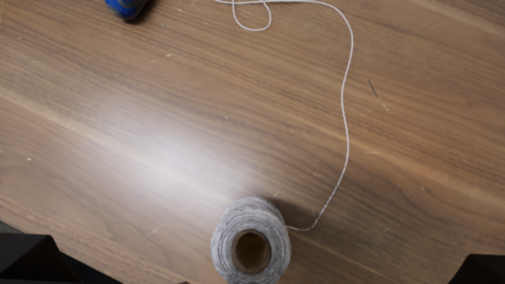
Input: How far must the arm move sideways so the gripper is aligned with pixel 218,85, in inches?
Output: Probably 1.7 in to the left.
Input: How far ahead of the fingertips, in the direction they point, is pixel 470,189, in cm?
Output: Roughly 12.4 cm.
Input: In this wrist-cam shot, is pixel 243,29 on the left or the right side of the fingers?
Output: Going by the photo, left.
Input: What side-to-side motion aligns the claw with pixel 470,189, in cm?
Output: Roughly 21.0 cm to the right for pixel 470,189.
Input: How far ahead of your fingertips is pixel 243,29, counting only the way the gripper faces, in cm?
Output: It's 19.8 cm.
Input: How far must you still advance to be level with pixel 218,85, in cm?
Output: Roughly 16.8 cm ahead of the tips.
